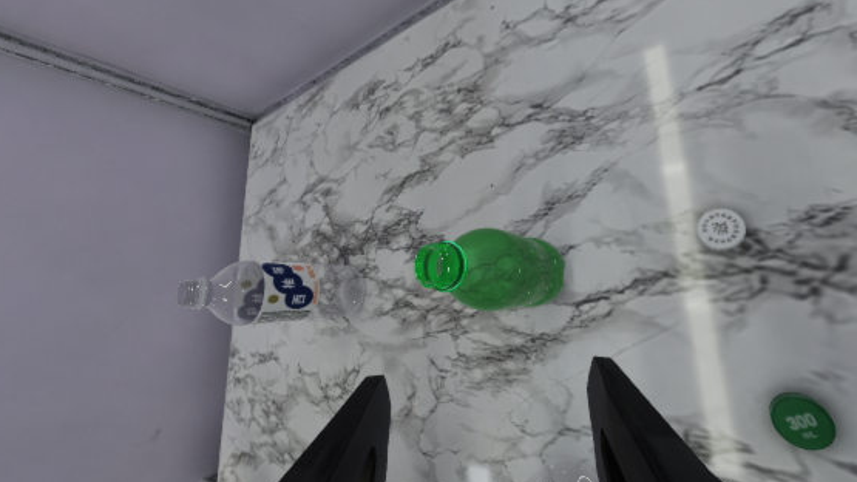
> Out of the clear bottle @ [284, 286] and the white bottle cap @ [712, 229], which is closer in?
The white bottle cap.
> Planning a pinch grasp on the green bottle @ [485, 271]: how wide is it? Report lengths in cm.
5.9 centimetres.
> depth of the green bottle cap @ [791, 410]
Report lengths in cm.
22.2 centimetres.
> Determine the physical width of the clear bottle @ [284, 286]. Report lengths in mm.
65 millimetres.
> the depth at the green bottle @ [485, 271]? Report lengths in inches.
9.1 inches.
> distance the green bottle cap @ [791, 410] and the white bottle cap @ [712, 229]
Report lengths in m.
0.120 metres.
